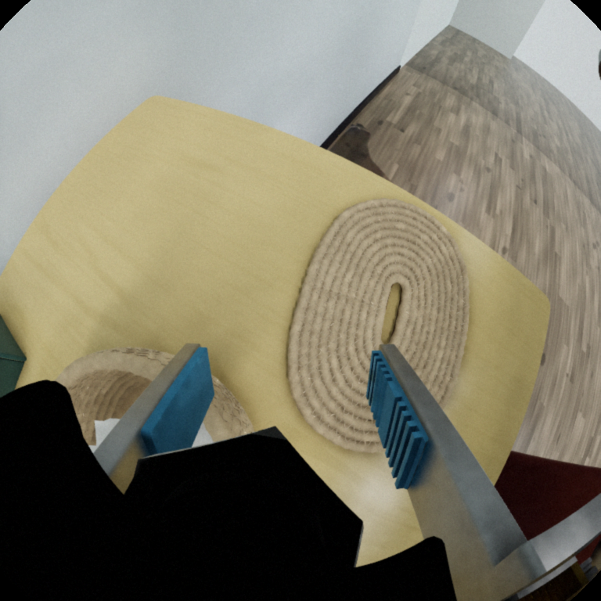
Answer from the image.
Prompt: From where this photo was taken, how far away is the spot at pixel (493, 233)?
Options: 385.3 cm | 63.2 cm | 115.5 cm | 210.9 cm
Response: 115.5 cm

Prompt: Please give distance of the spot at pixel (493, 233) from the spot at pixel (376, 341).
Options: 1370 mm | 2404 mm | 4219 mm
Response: 1370 mm

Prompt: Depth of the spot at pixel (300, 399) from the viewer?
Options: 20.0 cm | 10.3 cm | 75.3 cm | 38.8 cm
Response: 20.0 cm

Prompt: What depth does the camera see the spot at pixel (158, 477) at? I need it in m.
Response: 0.016 m.

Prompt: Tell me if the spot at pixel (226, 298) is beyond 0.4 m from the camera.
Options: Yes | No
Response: No

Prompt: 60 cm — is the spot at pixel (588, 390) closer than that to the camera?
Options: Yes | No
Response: No

